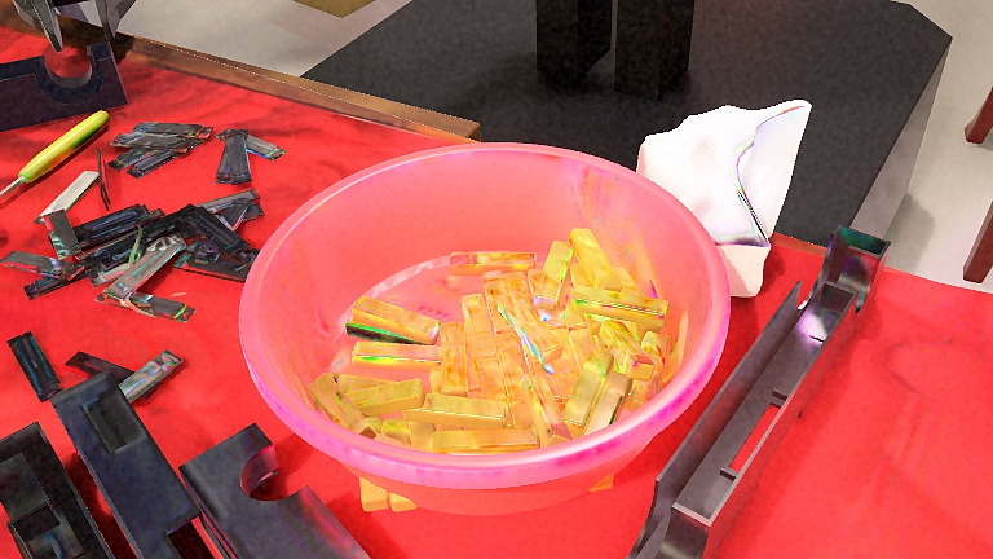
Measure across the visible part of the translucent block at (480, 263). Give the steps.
Physical size ≈ 3.7 cm
Opposite edges: (448, 263), (536, 263)
Apparent size = 536 - 448 = 88 px
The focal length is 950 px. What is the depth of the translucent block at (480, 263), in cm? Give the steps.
Depth = focal length × physical size / apparent size = 950 × 3.7 / 88 = 39.9 cm
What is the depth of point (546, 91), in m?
1.008
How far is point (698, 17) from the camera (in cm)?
112.0
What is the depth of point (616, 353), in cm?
34.2
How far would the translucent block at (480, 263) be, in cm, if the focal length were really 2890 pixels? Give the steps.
Depth = focal length × physical size / apparent size = 2890 × 3.7 / 88 = 121.5 cm
